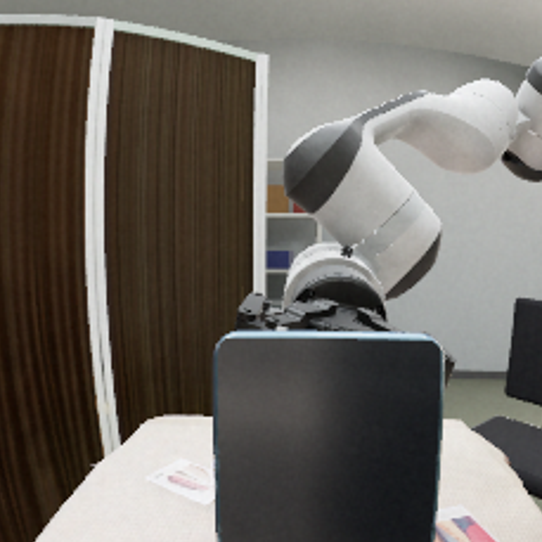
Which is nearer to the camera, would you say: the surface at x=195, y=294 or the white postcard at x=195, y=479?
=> the white postcard at x=195, y=479
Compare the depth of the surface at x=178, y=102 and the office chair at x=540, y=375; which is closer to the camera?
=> the surface at x=178, y=102
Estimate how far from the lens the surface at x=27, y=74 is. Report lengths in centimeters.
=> approximately 99.7 cm
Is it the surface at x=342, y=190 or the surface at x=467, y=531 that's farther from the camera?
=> the surface at x=467, y=531
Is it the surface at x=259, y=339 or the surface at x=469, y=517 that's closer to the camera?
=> the surface at x=259, y=339
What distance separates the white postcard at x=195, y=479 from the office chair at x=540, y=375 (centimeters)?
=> approximately 138.3 cm
